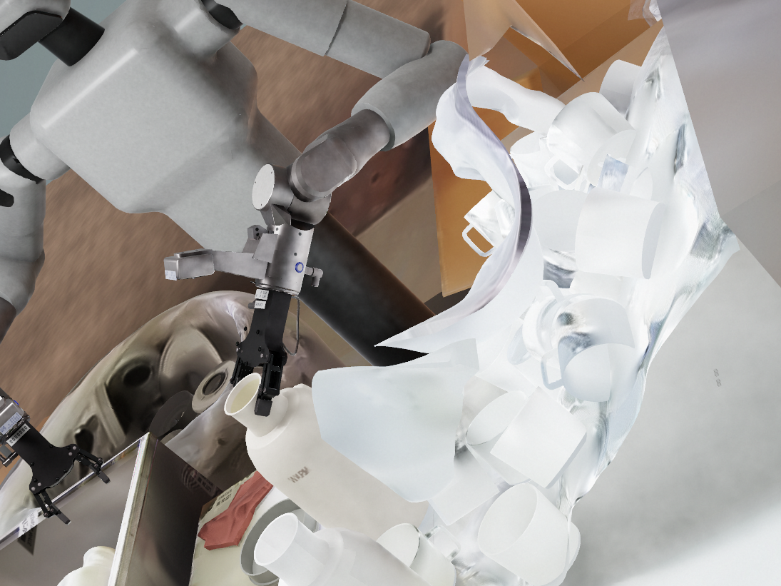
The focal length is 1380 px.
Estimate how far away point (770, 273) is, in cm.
126.1
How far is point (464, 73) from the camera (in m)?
1.567
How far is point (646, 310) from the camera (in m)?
1.407
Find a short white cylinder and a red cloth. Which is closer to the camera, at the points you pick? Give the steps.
Short white cylinder: pixel (513, 534), depth ≈ 154.5 cm
Red cloth: pixel (232, 525), depth ≈ 205.0 cm
Compare the depths: 154.5 < 205.0
Answer: short white cylinder
